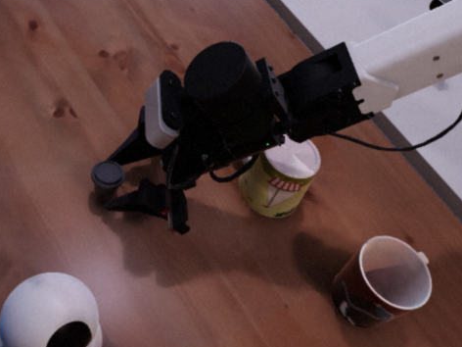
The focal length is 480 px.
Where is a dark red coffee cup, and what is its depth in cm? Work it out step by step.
Pixel: (390, 272)
Edge pixels: (351, 323), (414, 250)
Span in pixels = sqrt((414 - 351)^2 + (323 - 250)^2) = 96 px
Physical span ≈ 10.5 cm
Distance from the camera = focal length * physical span / span in pixels = 480 * 10.5 / 96 = 52.5 cm
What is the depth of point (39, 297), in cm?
35.4
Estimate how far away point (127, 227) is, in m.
0.533
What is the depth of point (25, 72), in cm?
62.2
